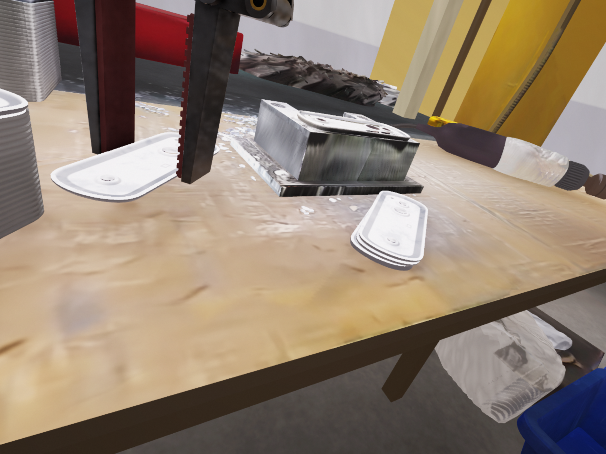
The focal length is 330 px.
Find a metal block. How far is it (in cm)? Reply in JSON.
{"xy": [357, 140], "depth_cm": 23.8}
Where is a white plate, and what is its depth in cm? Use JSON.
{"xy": [126, 163], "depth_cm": 15.9}
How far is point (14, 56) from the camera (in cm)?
23.3
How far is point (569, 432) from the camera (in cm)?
70.4
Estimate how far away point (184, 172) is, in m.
0.16
